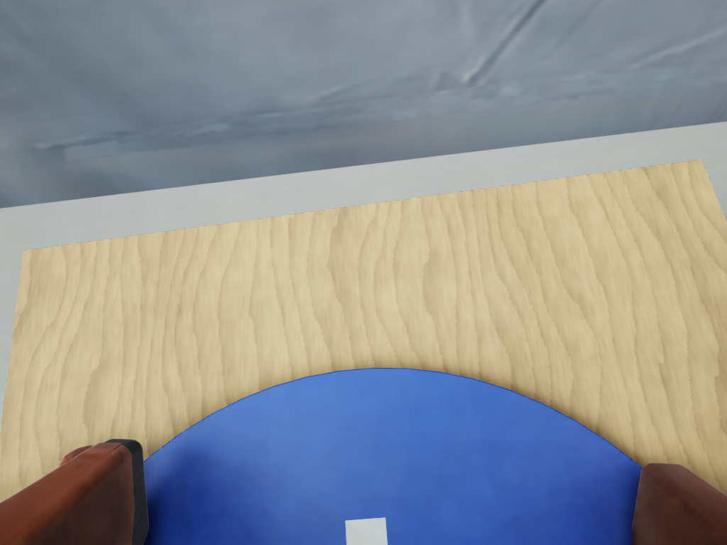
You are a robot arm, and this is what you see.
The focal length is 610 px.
The estimated depth of the spot at column 379, row 414 from the camera is 12.8 cm.
The distance from the spot at column 197, row 471 to the spot at column 432, row 119 is 30.8 cm.
Straight-line distance, the spot at column 131, row 144 to the spot at column 91, row 410: 28.3 cm.
In this photo, of the spot at column 197, row 471 and the spot at column 131, row 144, the one closer to the camera is the spot at column 197, row 471.
Of the spot at column 138, row 224 and the spot at column 384, row 76, the more distant from the viewpoint is the spot at column 384, row 76.
The spot at column 432, row 119 appears at a camera distance of 39.0 cm.
